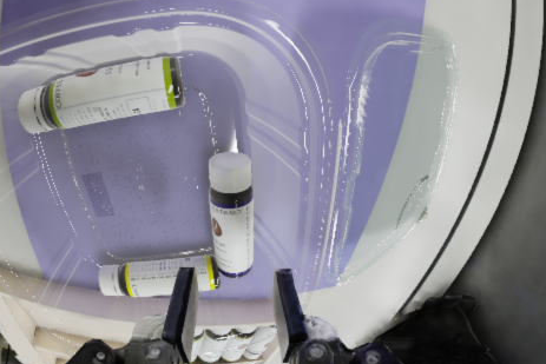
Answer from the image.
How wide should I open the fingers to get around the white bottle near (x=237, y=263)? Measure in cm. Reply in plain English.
For the white bottle near (x=237, y=263), the width is 2.3cm.

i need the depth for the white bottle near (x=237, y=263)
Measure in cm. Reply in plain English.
The camera is separated from the white bottle near (x=237, y=263) by 14.7cm.

